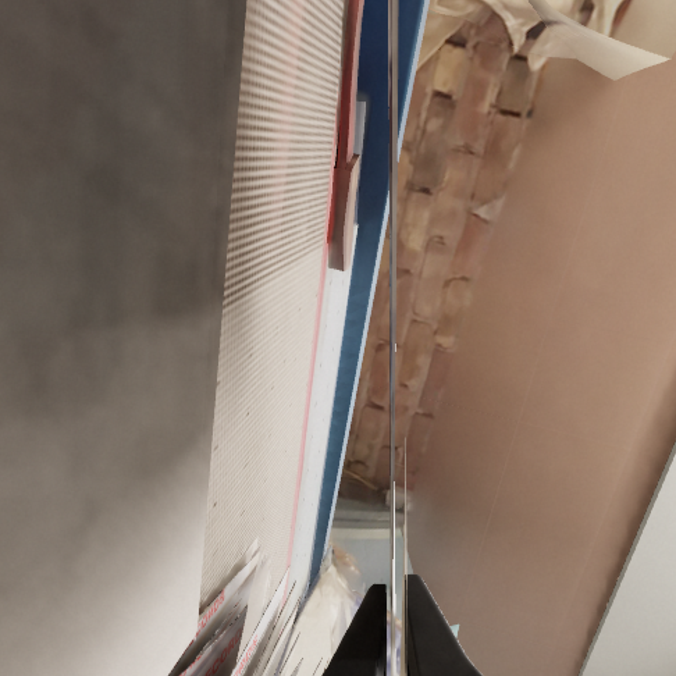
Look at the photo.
Measured against the claw, pixel <258, 74> lies left.
Measured left/right from the fingertips, pixel <93, 95> sits 89 mm to the left.
In the pointing direction, the distance still to close between the jaws and pixel <258, 74> is 265 mm.
For the arm to point straight at pixel <93, 95>, its up/down shift in the gripper's own frame is 107 mm up.
Pixel <93, 95> has a depth from the camera of 151 mm.
